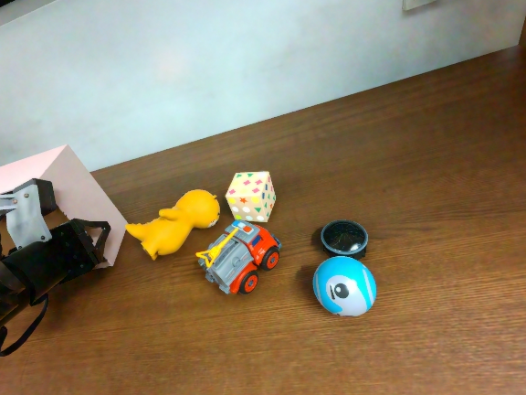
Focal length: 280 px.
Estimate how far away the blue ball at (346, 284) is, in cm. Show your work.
Physical span ≈ 5.7 cm
Edges: (324, 307), (365, 266)
Span in the image = sqrt((365 - 324)^2 + (307 - 266)^2) = 58 px
Depth = focal length * physical span / span in the image = 280 * 5.7 / 58 = 27.5 cm
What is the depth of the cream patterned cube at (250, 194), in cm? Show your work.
Physical span ≈ 7.8 cm
Edges: (250, 171), (250, 221)
Span in the image = 221 - 171 = 50 px
Depth = focal length * physical span / span in the image = 280 * 7.8 / 50 = 43.7 cm
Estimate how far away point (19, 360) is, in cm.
39.3
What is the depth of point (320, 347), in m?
0.286
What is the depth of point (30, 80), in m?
0.640
